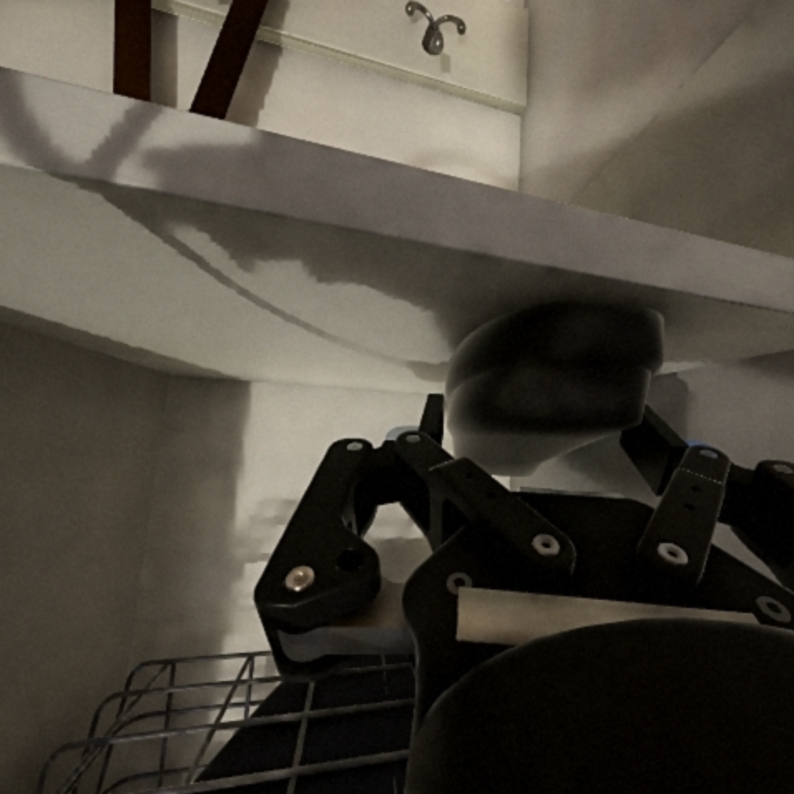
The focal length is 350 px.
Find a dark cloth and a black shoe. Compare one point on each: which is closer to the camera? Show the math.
Dark cloth: at (323, 744), depth: about 20.9 cm
Black shoe: at (512, 392), depth: about 12.4 cm
Depths: 12.4 < 20.9
Answer: black shoe
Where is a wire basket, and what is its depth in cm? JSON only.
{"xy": [175, 789], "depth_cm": 17.5}
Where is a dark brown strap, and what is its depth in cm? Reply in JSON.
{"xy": [238, 44], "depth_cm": 33.0}
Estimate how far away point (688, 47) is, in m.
0.210
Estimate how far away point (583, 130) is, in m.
0.311
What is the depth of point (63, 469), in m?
0.218
